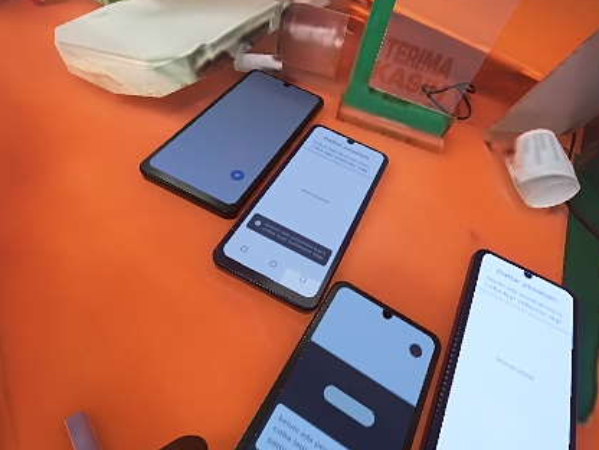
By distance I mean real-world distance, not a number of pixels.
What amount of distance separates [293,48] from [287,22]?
0.021 meters

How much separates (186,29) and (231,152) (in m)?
0.133

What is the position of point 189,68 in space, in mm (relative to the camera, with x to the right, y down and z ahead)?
(-92, -126, 265)

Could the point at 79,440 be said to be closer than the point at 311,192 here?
Yes

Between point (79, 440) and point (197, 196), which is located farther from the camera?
point (197, 196)

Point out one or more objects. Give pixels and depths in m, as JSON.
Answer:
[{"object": "clear acrylic sign", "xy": [444, 18], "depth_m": 0.247}]

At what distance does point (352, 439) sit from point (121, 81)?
292 mm

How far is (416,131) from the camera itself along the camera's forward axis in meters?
0.301

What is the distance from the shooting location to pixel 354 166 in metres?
0.257

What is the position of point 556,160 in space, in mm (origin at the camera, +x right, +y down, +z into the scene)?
(212, -50, 260)

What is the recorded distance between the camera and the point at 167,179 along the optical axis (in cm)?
21.8

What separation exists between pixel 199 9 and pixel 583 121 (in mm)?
412

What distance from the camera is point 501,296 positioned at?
0.204 metres

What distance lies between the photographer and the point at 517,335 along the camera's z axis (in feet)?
0.615

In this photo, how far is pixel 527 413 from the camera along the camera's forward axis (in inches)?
6.26

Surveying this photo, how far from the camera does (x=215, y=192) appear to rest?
21.7cm

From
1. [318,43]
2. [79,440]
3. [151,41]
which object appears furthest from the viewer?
[318,43]

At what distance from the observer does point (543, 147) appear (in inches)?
10.66
